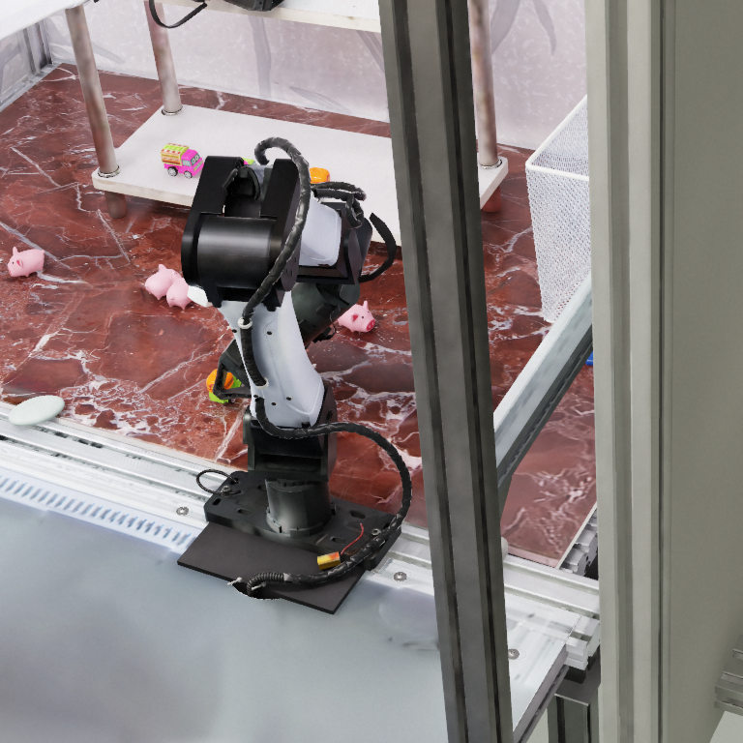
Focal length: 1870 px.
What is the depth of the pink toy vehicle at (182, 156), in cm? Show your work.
Physical span ≈ 3.5 cm
Edge pixels: (179, 173), (184, 145)
Apparent span = √((184 - 179)² + (173 - 145)²) = 28 px
Distance = focal length · physical span / apparent span = 1870 · 3.5 / 28 = 233.8 cm
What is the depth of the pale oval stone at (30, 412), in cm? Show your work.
Physical span ≈ 6.6 cm
Edge pixels: (8, 420), (64, 401)
Apparent span = √((64 - 8)² + (420 - 401)²) = 59 px
Distance = focal length · physical span / apparent span = 1870 · 6.6 / 59 = 209.2 cm
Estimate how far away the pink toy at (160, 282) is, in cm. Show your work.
Physical span ≈ 3.8 cm
Edge pixels: (152, 293), (171, 269)
Apparent span = √((171 - 152)² + (293 - 269)²) = 31 px
Distance = focal length · physical span / apparent span = 1870 · 3.8 / 31 = 229.2 cm
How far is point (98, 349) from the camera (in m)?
2.191
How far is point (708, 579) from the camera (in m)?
1.586
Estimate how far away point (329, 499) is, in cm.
187.8
